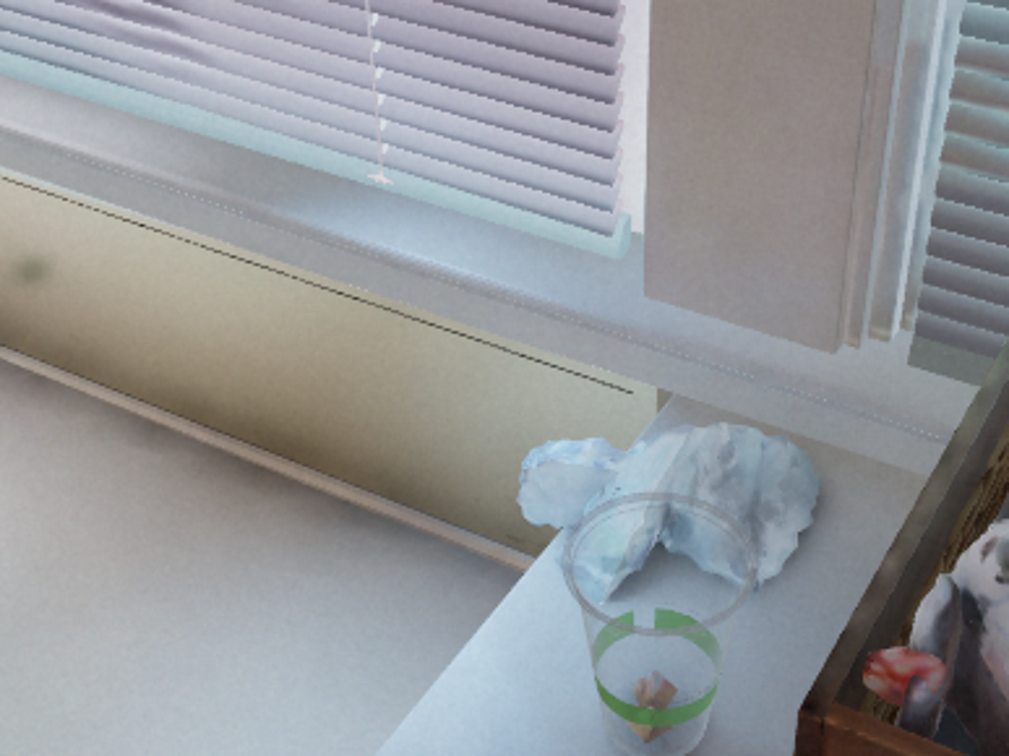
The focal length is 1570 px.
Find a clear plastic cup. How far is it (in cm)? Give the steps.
Pixel: (647, 572)
Edges: (604, 724), (683, 495)
Apparent size = sqrt((683 - 604)**2 + (724 - 495)**2) = 242 px
True size ~ 11.9 cm
Depth = focal length * true size / apparent size = 1570 * 11.9 / 242 = 77.2 cm
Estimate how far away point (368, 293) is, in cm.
111.6
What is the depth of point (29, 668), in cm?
109.0
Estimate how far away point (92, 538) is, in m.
1.20
